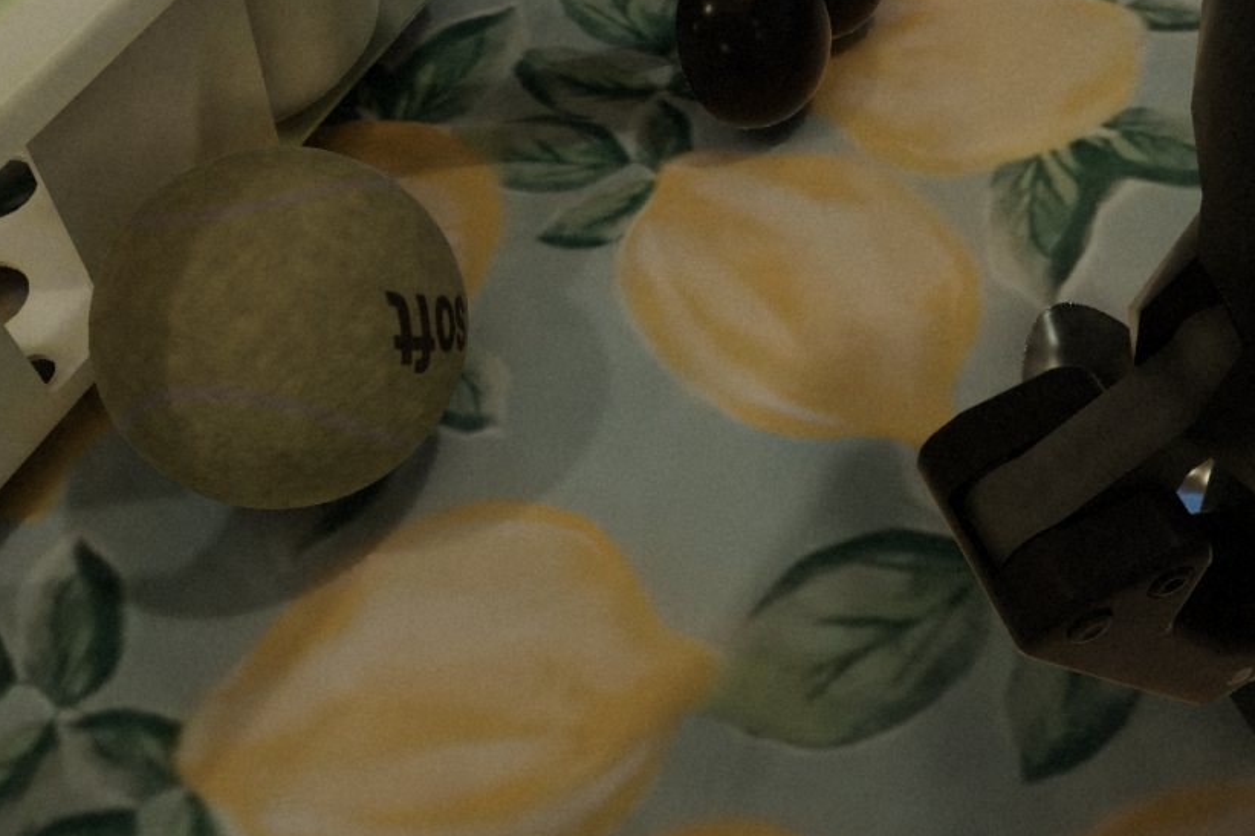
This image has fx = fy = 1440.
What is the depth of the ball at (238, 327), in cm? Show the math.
Real size ~ 6.4 cm
Edge pixels: (88, 327), (467, 327)
Size in the image = 467 - 88 = 379 px
Distance = focal length * real size / size in the image = 1440 * 6.4 / 379 = 24.3 cm
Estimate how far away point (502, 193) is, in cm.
33.8
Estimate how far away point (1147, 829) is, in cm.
24.0
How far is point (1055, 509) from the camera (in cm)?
15.8
